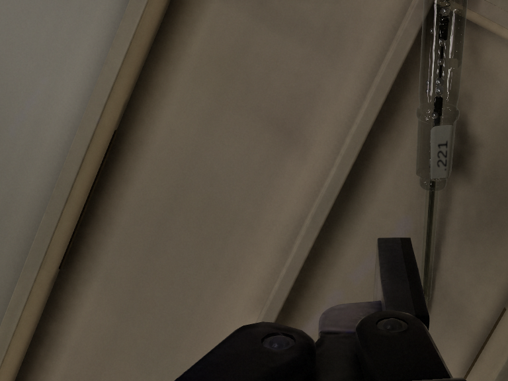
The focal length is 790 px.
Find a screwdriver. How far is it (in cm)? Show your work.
Position in the image: (450, 44)
Endpoints: (416, 151), (453, 153)
Apparent span = sqrt((453 - 416)^2 + (153 - 151)^2) = 37 px
Actual span: about 1.3 cm
Depth = focal length * actual span / apparent span = 790 * 1.3 / 37 = 27.8 cm
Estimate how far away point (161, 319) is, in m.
0.323
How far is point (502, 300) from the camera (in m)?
0.326
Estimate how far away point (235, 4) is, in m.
0.290
